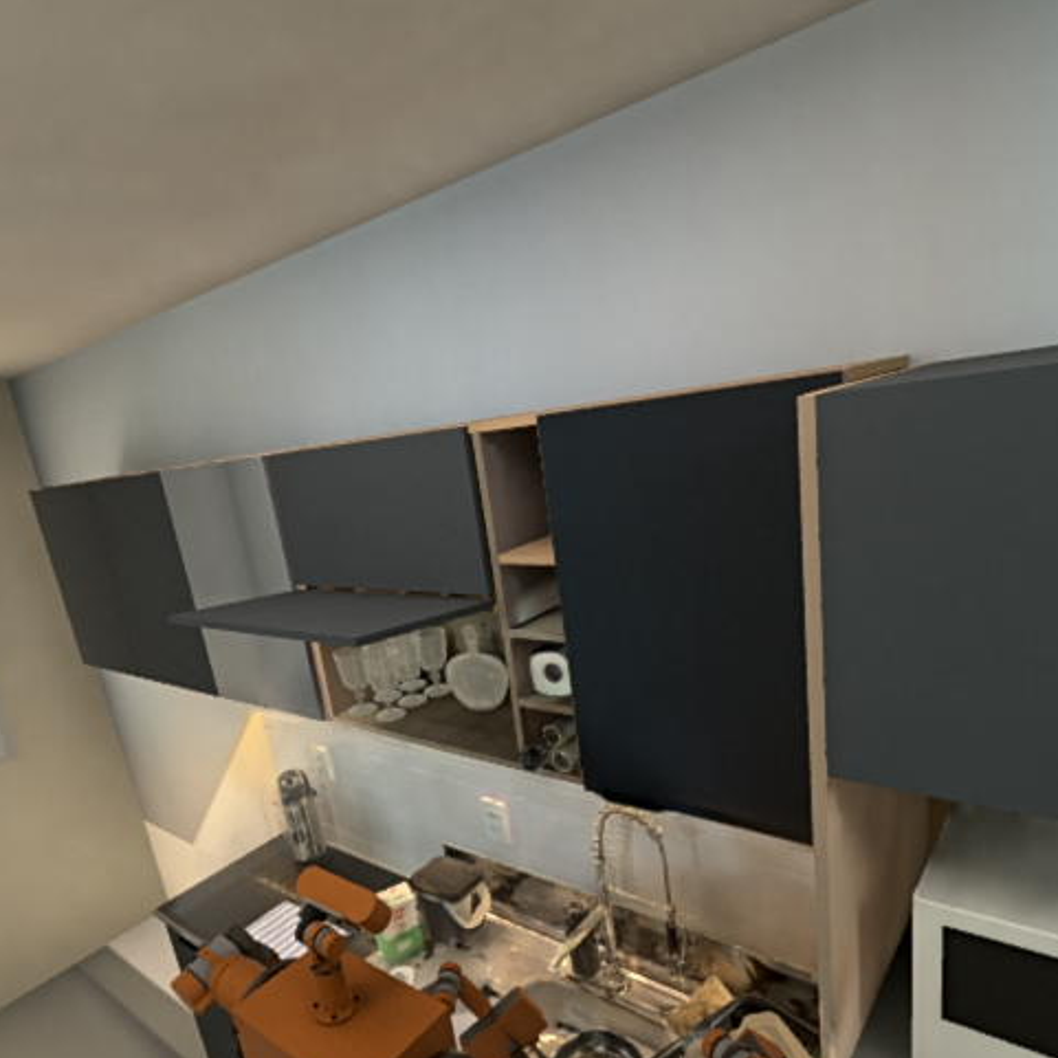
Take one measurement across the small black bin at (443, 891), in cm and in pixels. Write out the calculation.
Actual size: about 22.4 cm
Edges: (437, 858), (467, 941)
Apparent size = sqrt((467 - 437)^2 + (941 - 858)^2) = 88 px
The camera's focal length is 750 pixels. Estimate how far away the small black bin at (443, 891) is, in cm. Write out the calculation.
Depth = focal length * actual size / apparent size = 750 * 22.4 / 88 = 190.9 cm
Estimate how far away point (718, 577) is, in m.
1.038
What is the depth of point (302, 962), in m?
1.137
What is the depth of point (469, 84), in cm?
103.5
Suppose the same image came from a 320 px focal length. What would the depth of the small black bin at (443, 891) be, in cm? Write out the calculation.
Depth = focal length * actual size / apparent size = 320 * 22.4 / 88 = 81.5 cm
